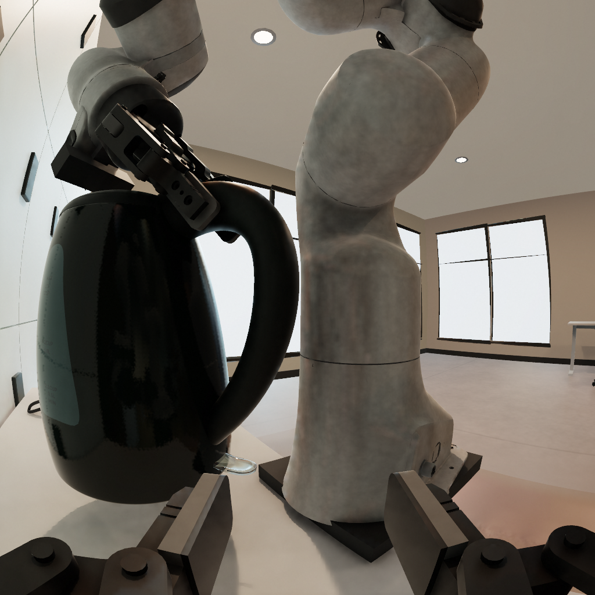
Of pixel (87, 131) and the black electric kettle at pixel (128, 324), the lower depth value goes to the black electric kettle at pixel (128, 324).
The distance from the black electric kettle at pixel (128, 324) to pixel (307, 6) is 40.9 cm.
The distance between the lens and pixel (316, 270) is 24.0 cm.
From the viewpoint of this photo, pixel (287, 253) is 17.2 cm away.
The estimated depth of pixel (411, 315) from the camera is 22.7 cm.
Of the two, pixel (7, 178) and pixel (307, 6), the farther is pixel (7, 178).
